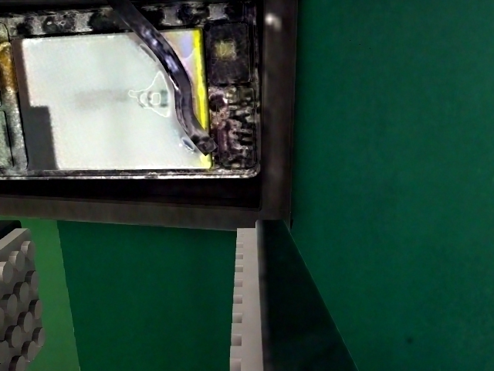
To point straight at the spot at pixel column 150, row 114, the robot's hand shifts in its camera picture up.
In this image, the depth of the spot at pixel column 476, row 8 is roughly 19.9cm.
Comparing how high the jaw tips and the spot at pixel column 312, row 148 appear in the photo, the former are lower.
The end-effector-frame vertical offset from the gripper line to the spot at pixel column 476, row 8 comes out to 5.6cm up.
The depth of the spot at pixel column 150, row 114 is 21.4cm.
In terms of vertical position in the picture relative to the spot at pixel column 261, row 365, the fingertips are further up.
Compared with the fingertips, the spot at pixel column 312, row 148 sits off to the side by 4.8cm to the right.
